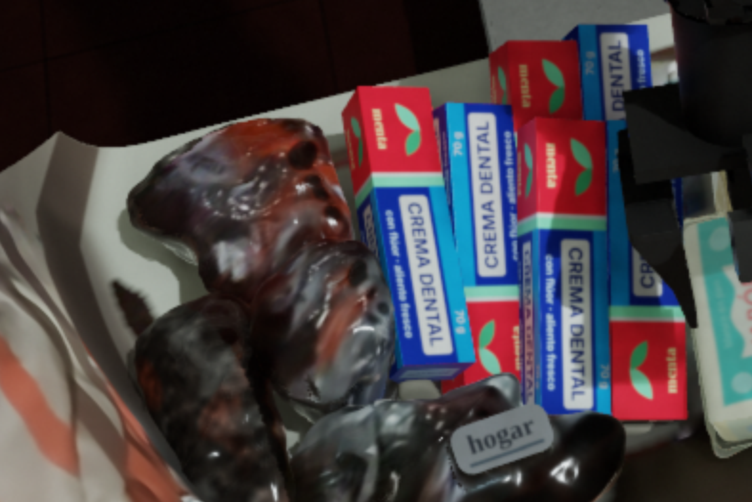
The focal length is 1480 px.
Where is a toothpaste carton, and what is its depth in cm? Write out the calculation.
Position in the image: (544, 230)
Edges: (517, 266), (606, 264)
Apparent size = √((606 − 517)² + (266 − 264)²) = 89 px
Real size ≈ 4.3 cm
Depth = focal length × real size / apparent size = 1480 × 4.3 / 89 = 71.5 cm
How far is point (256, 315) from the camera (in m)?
0.693
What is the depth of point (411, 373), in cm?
68.8
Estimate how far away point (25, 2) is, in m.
1.608
